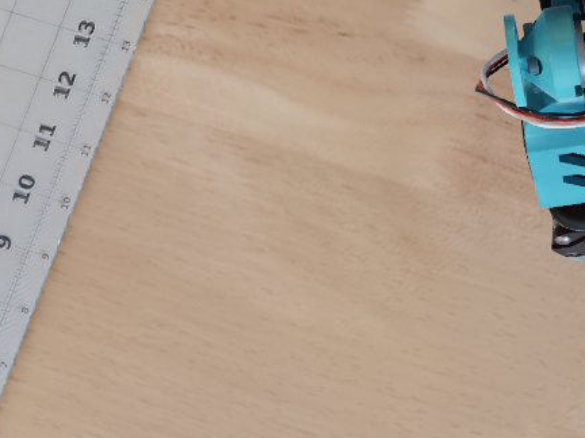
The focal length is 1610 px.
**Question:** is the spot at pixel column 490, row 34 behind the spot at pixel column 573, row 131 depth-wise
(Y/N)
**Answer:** Y

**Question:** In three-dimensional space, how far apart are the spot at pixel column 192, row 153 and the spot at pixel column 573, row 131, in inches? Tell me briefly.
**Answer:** Best guess: 12 in.

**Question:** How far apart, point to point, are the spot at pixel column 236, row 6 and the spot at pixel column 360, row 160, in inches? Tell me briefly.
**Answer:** Looks like 4 in.

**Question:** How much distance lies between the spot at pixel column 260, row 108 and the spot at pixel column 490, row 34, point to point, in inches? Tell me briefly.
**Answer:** That's roughly 4 in.

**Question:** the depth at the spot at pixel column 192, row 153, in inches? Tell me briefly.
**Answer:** Depth: 28 in.

